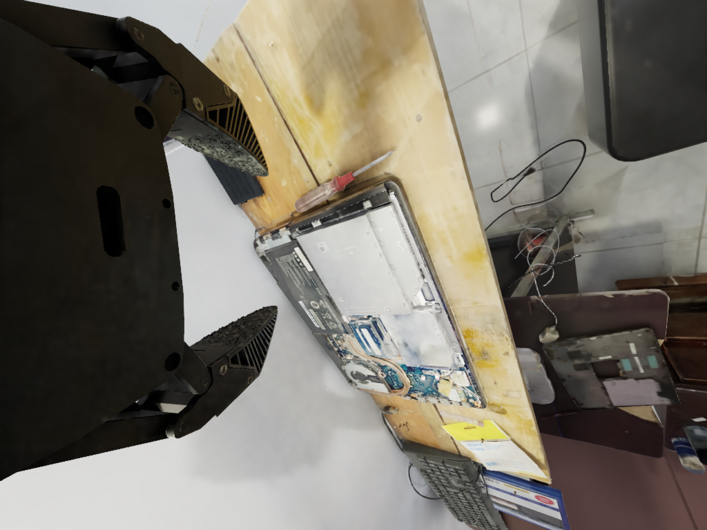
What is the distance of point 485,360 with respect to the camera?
297 mm

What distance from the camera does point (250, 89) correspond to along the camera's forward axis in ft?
0.754

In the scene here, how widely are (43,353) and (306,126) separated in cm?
23.4

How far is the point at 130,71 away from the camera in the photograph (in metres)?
0.089

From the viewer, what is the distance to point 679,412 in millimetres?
775

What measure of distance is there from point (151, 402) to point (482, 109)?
4.371ft

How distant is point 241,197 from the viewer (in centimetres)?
30.9

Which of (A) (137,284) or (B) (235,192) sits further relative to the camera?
(B) (235,192)

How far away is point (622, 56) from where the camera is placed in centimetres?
60.1

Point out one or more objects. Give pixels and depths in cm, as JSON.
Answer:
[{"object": "black laptop battery", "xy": [309, 290], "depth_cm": 33.4}, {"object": "dark laptop back cover", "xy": [638, 351], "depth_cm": 61.6}, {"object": "flat blue-white box", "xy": [545, 504], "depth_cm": 43.8}, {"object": "shiny silver hard drive", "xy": [408, 330], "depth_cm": 29.9}, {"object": "silver optical drive", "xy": [364, 283], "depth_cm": 27.9}]

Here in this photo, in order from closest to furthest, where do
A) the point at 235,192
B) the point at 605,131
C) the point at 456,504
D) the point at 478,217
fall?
the point at 478,217
the point at 235,192
the point at 456,504
the point at 605,131

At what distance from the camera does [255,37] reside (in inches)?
7.94

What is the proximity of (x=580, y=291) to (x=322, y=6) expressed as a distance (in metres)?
1.634

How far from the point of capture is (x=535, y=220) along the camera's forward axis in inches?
45.58

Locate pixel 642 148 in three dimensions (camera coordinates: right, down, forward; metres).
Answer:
(0.809, -0.328, 0.672)

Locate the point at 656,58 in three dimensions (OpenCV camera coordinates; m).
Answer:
(0.735, -0.501, 0.581)

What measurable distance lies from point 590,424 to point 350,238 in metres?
1.150

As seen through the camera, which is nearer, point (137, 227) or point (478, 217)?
point (137, 227)
